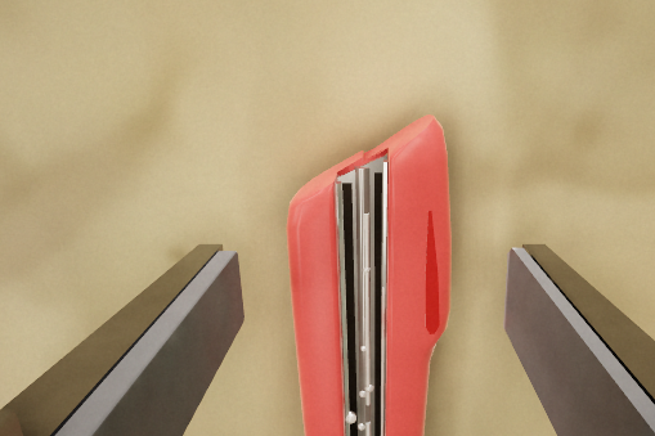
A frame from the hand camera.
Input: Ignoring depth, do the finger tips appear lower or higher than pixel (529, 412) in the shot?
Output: higher
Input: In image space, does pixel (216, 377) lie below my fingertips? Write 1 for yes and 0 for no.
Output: 1
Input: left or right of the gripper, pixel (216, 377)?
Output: left
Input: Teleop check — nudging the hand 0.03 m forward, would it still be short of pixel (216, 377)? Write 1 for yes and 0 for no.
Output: 0
